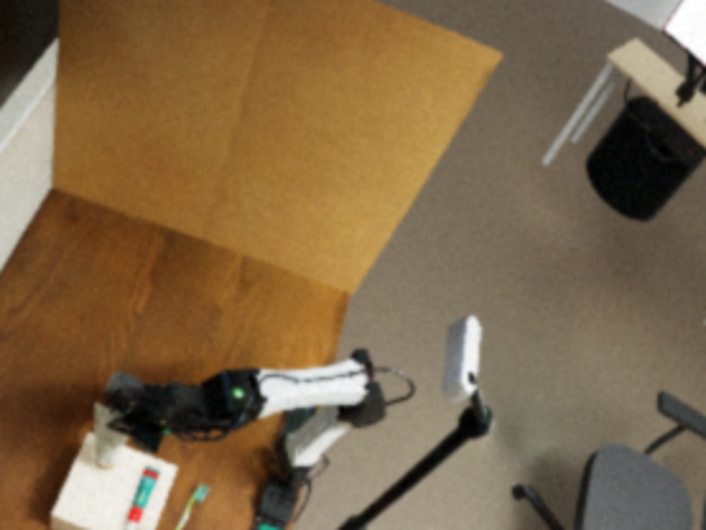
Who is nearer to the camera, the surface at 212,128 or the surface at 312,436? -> the surface at 312,436
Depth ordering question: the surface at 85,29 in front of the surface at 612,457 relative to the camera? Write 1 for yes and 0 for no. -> 1
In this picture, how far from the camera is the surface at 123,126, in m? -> 1.62 meters
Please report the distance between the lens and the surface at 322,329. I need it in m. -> 1.82 meters
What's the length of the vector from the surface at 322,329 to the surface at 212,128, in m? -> 0.56 meters
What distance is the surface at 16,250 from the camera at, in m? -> 1.64 meters
